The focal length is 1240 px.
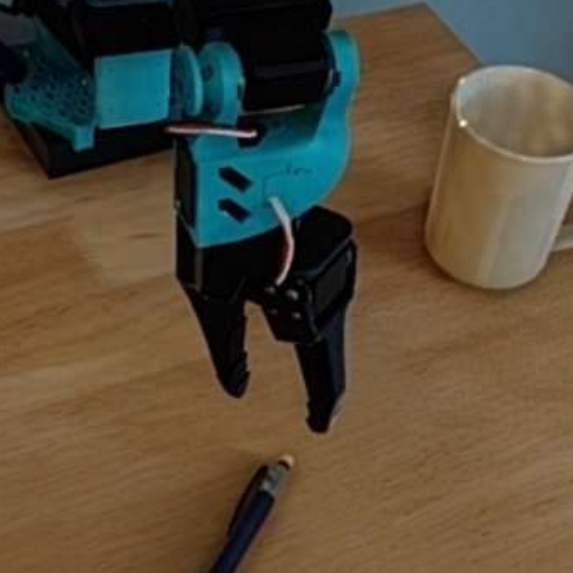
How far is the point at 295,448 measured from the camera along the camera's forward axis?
1.964 feet

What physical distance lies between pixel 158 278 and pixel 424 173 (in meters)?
0.187

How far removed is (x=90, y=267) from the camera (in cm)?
67.2

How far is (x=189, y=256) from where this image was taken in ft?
1.684

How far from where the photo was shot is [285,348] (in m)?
0.644

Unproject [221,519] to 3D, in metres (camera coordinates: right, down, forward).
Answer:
(-0.030, 0.107, 0.565)

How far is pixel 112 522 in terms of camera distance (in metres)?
0.558

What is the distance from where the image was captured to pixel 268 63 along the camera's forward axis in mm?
448

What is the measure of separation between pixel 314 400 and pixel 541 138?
24.2cm

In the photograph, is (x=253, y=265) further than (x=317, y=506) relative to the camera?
No

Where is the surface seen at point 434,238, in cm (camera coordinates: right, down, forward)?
(8.3, -2.7, 69.0)

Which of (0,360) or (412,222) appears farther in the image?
(412,222)

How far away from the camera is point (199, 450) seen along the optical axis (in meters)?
0.592

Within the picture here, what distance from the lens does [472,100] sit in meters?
0.673

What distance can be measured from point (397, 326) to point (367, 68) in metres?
0.232

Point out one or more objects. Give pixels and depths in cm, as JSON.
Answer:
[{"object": "white mug", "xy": [528, 133], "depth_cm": 69.4}]

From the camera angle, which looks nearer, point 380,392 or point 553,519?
point 553,519

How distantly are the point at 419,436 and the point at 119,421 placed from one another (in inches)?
5.81
